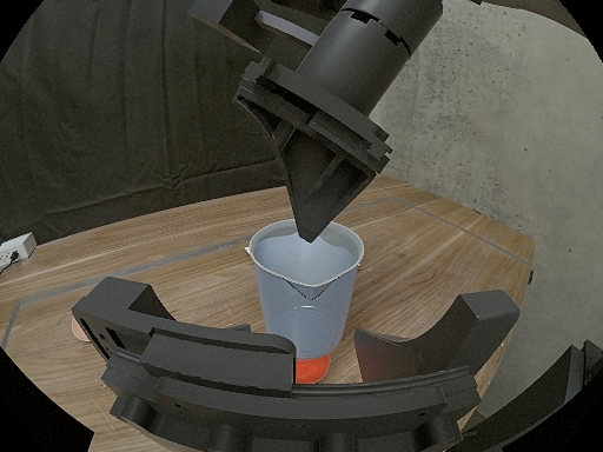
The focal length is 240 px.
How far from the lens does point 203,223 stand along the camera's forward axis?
1.725 ft

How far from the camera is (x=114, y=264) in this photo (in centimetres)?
35.7

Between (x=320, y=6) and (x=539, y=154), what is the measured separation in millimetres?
778

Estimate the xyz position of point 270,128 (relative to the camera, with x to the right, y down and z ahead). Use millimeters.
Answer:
(-20, -63, 143)

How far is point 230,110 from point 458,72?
77.5 cm

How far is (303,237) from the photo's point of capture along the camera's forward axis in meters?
0.188

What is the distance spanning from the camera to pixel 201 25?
42.1 cm

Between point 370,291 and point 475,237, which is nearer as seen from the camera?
point 370,291

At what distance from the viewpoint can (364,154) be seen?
4.91 inches

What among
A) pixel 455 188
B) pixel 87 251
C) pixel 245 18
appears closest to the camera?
pixel 245 18

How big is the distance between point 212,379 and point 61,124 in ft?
2.194

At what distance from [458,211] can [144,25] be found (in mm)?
1058

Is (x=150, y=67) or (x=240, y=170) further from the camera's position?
(x=240, y=170)

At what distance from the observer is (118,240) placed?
0.432 meters

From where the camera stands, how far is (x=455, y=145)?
683mm

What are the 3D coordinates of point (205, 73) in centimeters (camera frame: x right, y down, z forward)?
(-25.1, -39.9, 49.3)

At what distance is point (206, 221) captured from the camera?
0.532 metres
